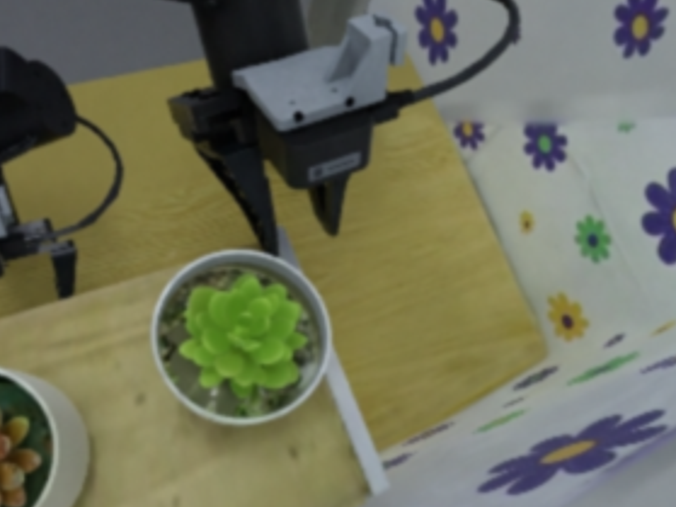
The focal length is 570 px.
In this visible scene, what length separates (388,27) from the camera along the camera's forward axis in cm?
25.0

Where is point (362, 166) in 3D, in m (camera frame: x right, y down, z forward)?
(0.009, -0.038, 0.264)

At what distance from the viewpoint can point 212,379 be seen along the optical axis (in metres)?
0.276

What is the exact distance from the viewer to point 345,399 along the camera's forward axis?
0.350 m

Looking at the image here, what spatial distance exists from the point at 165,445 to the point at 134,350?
64 millimetres

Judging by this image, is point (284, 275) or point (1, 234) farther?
point (1, 234)

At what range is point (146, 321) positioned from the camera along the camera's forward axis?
1.185 feet

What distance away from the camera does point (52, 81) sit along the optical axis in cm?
43.5

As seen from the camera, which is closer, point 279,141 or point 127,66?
point 279,141

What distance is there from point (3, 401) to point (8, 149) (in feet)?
0.755

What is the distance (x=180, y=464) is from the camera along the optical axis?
0.332m

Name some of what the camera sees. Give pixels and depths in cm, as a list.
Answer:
- red green succulent (3, 488): 24.7 cm
- bright green succulent (277, 340): 27.3 cm

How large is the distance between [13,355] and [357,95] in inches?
10.14

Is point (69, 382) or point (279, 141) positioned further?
point (69, 382)

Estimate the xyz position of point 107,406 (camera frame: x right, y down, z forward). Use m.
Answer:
(-0.145, 0.095, 0.334)

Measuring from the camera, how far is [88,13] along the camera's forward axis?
1.681 meters

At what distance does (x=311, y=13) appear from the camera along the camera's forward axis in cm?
60.6

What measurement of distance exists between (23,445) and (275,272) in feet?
0.518
